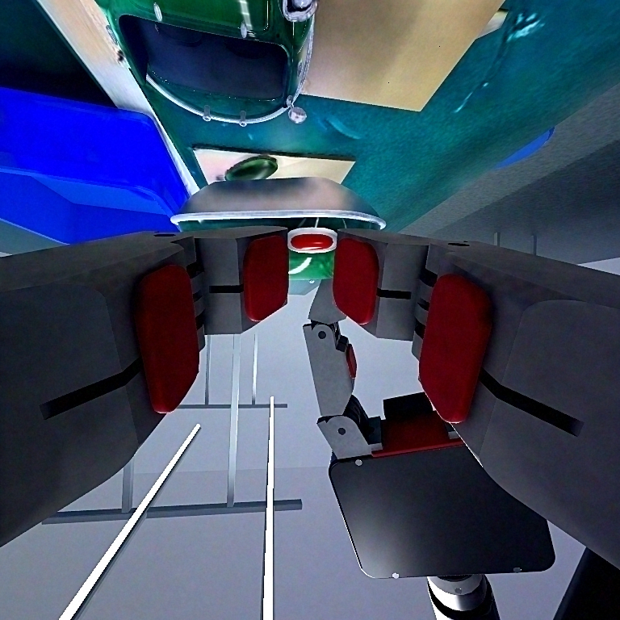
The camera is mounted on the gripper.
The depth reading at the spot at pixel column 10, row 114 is thirty-two centimetres.
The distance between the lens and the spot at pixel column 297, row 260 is sixteen centimetres.
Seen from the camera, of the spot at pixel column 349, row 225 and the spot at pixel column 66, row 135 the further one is the spot at pixel column 66, row 135.
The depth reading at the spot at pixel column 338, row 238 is thirteen centimetres.
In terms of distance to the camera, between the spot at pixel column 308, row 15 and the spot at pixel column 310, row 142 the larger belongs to the spot at pixel column 310, row 142.
